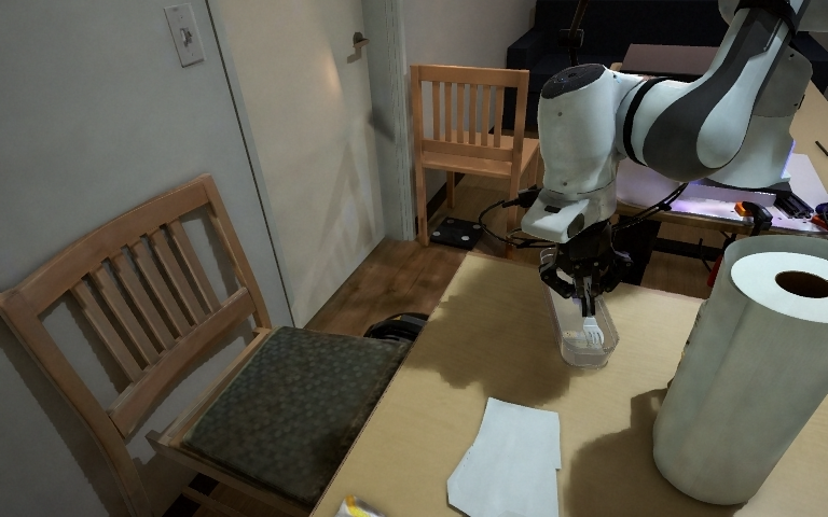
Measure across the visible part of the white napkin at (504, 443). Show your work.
Real size ≈ 14.4 cm
Opposite edges: (504, 402), (504, 510)
Apparent size = 510 - 402 = 108 px
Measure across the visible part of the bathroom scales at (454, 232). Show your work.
Real size ≈ 23.3 cm
Opposite edges: (436, 228), (479, 238)
Apparent size = sqrt((479 - 436)^2 + (238 - 228)^2) = 44 px
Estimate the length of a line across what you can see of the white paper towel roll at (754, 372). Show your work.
Real size ≈ 30.9 cm
Opposite edges: (702, 500), (811, 237)
Apparent size = sqrt((811 - 702)^2 + (500 - 237)^2) = 285 px
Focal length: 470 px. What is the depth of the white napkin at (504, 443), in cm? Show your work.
Distance = focal length * real size / apparent size = 470 * 14.4 / 108 = 62.7 cm
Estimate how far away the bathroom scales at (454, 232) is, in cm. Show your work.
Distance = focal length * real size / apparent size = 470 * 23.3 / 44 = 248.9 cm
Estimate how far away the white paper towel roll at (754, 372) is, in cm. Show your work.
Distance = focal length * real size / apparent size = 470 * 30.9 / 285 = 51.0 cm
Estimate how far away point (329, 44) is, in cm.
167.2
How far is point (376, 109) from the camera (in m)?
2.03
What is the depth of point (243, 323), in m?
1.35
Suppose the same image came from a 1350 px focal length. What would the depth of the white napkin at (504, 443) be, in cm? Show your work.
Distance = focal length * real size / apparent size = 1350 * 14.4 / 108 = 180.0 cm
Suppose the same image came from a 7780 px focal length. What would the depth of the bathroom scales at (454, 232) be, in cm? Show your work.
Distance = focal length * real size / apparent size = 7780 * 23.3 / 44 = 4119.9 cm
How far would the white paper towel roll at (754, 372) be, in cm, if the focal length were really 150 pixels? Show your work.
Distance = focal length * real size / apparent size = 150 * 30.9 / 285 = 16.3 cm
